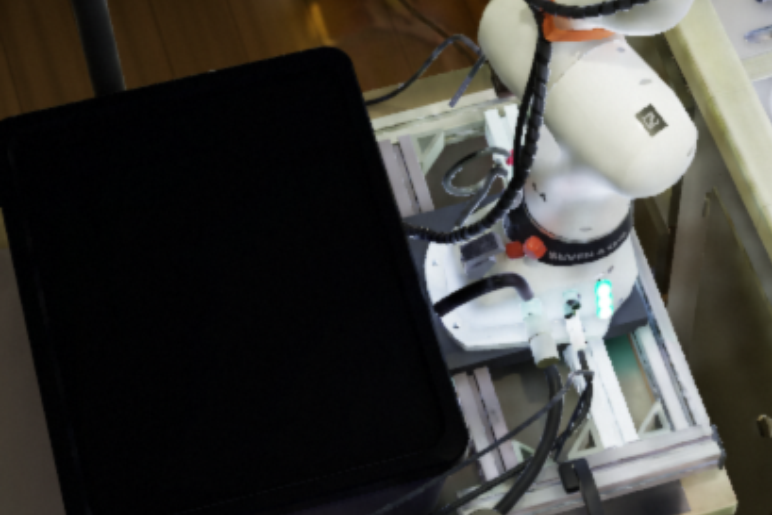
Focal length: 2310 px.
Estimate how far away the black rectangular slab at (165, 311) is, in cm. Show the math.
Real span ≈ 38.8 cm
Endpoints: (30, 345), (411, 250)
Span in pixels = √((411 - 30)² + (345 - 250)²) = 393 px
Depth = focal length × real span / span in pixels = 2310 × 38.8 / 393 = 228.1 cm
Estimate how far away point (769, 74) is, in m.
2.70
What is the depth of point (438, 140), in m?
2.58
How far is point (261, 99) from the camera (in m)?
2.44
